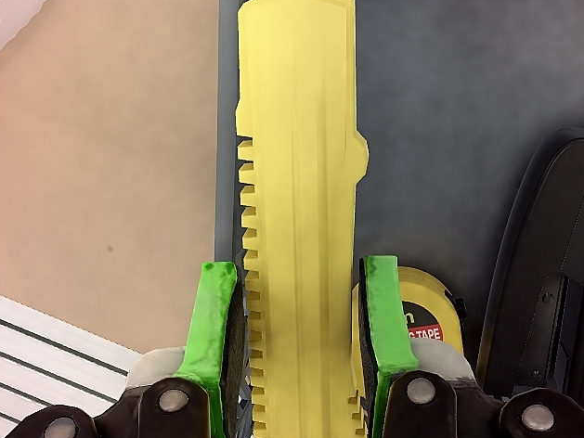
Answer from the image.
Q1. How far is the black stapler from my fingertips?
A1. 0.148 m

